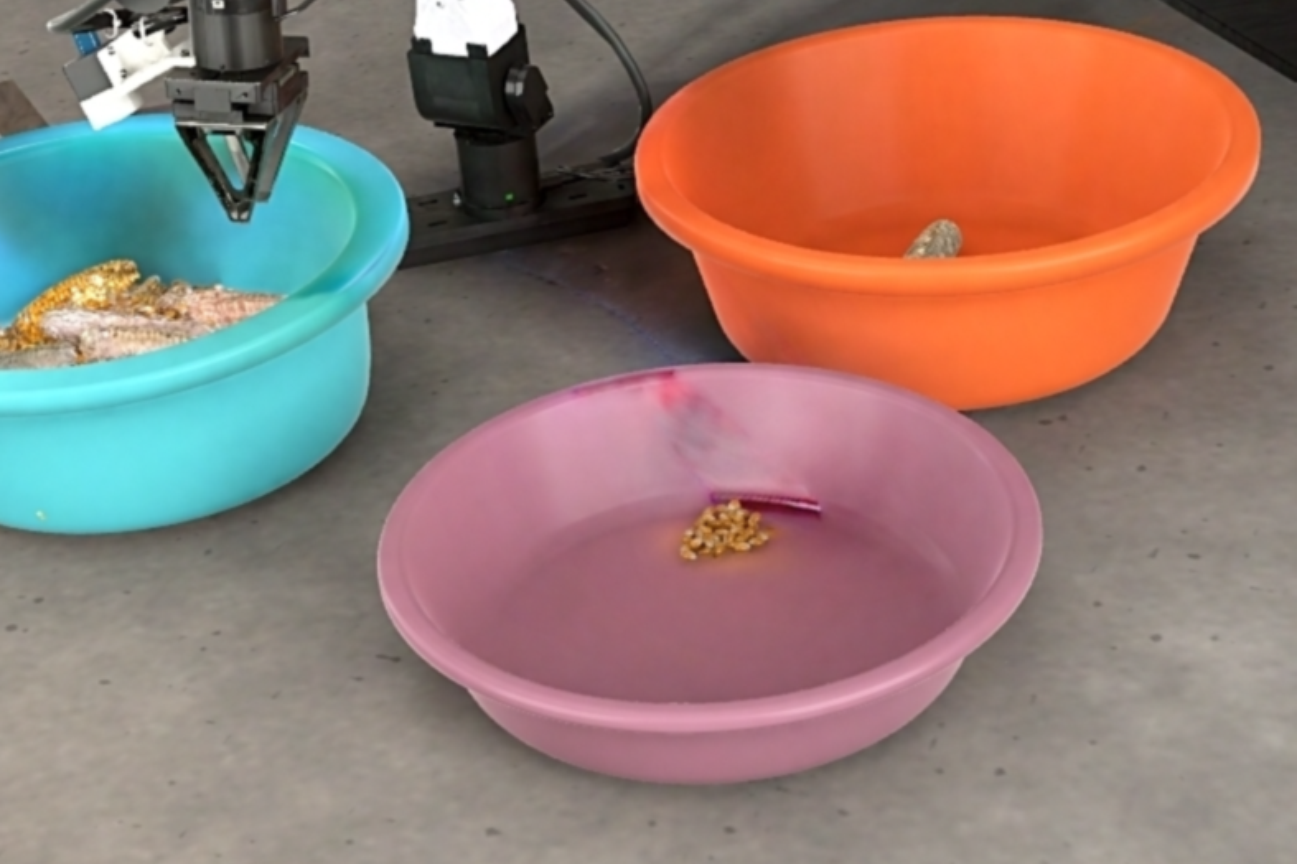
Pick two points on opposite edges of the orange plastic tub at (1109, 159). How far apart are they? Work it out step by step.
Physical size ≈ 36.1 cm
Edges: (647, 213), (1227, 213)
Size in pixels = 1227 − 647 = 580 px
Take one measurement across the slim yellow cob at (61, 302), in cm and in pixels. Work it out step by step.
Physical size ≈ 10.5 cm
Edges: (11, 333), (132, 260)
Size in pixels = √((132 − 11)² + (333 − 260)²) = 141 px
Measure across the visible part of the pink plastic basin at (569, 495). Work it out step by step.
Physical size ≈ 35.9 cm
Edges: (377, 573), (1034, 573)
Size in pixels = 1034 − 377 = 657 px
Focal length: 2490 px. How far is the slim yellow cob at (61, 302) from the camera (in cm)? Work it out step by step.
Distance from the camera = focal length × physical size / size in pixels = 2490 × 10.5 / 141 = 185.4 cm
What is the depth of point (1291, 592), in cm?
142.3
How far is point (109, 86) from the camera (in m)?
1.582
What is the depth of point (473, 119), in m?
1.825
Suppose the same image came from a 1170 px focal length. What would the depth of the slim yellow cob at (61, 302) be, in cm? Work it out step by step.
Distance from the camera = focal length × physical size / size in pixels = 1170 × 10.5 / 141 = 87.1 cm
